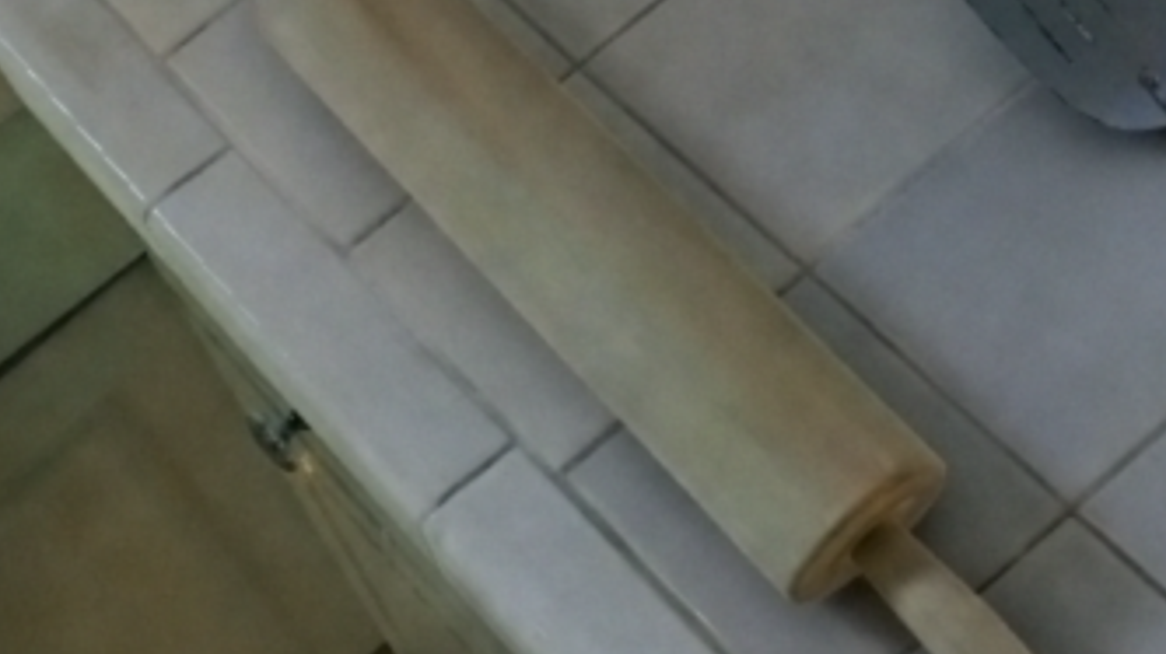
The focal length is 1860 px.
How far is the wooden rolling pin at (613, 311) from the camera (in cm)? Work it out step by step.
Real span ~ 5.7 cm
Edge pixels: (565, 360), (701, 224)
Span in pixels = sqrt((701 - 565)**2 + (360 - 224)**2) = 192 px
Distance from the camera = focal length * real span / span in pixels = 1860 * 5.7 / 192 = 55.2 cm
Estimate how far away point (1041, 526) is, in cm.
54.6
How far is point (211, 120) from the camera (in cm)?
65.8
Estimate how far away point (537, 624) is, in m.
0.564
